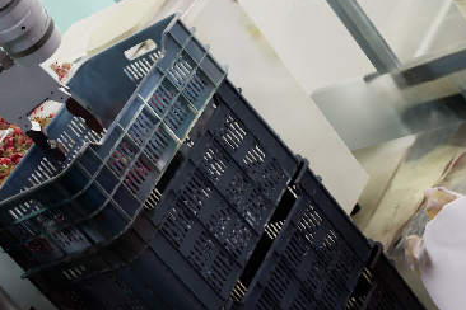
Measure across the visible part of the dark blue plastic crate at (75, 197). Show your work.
Physical size ≈ 67.0 cm
Edge pixels: (15, 262), (194, 26)
Size in pixels = √((194 - 15)² + (262 - 26)²) = 296 px
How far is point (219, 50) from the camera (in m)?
3.650
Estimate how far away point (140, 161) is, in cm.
273.8
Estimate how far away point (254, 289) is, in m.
2.811
